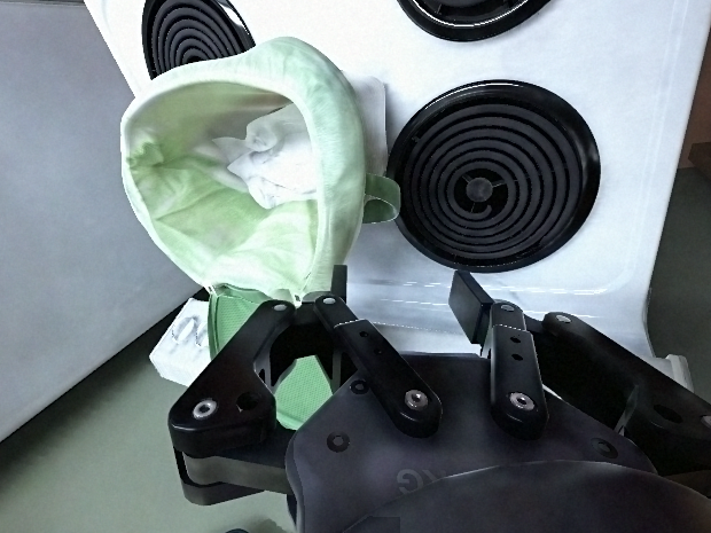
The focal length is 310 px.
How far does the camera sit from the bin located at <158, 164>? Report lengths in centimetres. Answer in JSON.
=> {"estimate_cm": 34.4}
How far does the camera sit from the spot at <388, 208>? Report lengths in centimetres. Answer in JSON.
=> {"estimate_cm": 35.1}
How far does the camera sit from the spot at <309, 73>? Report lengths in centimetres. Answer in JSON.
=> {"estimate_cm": 20.2}
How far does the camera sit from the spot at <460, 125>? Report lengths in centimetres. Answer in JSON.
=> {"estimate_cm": 35.8}
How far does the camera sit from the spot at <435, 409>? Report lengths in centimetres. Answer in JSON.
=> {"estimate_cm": 7.0}
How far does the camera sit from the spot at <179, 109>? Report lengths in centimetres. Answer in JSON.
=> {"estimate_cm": 30.2}
